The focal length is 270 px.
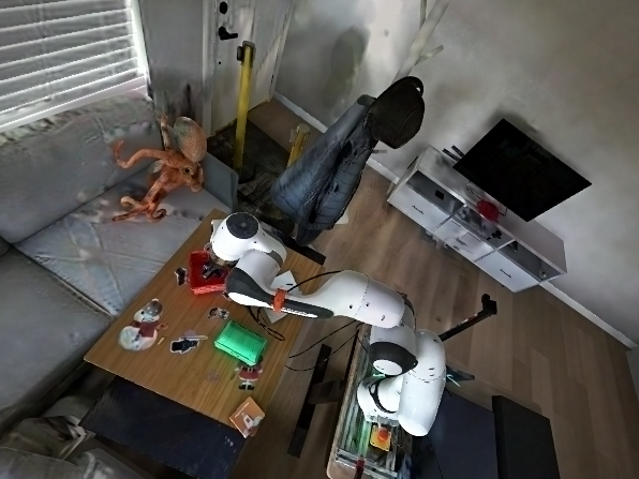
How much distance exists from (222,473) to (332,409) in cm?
79.5

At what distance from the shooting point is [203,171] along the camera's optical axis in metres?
1.678

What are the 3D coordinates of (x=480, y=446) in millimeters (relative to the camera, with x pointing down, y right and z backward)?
(919, 718, -1190)

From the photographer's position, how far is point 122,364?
751 mm

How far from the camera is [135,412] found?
3.651ft

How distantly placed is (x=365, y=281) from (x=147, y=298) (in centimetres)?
67.7

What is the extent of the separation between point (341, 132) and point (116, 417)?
1424 millimetres

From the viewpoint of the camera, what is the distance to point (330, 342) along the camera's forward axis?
1.941m

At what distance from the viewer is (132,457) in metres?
1.327

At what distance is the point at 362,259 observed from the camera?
7.921 ft

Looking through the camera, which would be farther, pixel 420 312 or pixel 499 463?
pixel 420 312

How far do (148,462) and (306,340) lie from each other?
0.999 meters

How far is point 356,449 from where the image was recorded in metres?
1.039

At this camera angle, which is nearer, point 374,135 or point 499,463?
point 374,135

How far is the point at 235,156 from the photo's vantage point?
2167 mm

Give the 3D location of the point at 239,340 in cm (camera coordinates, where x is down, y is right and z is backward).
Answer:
(29.0, -22.9, -78.7)

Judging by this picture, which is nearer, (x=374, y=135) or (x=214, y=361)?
(x=214, y=361)
